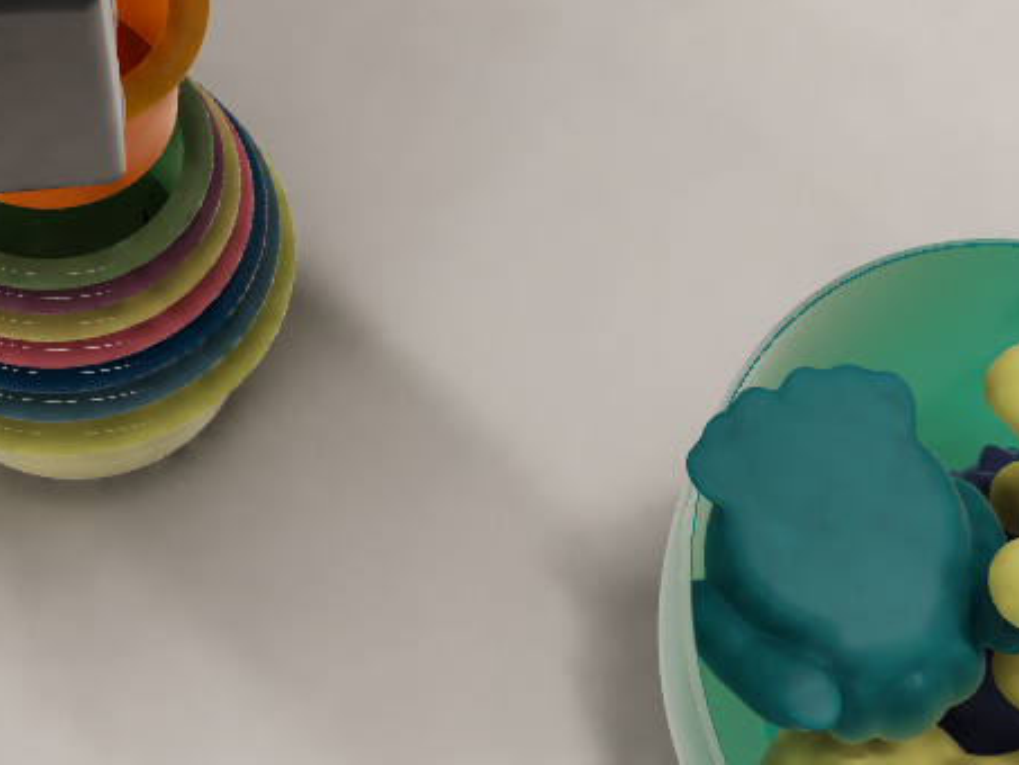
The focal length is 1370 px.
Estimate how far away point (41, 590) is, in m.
0.282
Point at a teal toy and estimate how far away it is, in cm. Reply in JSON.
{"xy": [907, 610], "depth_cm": 21.4}
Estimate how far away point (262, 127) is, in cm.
33.9
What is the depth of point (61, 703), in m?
0.274
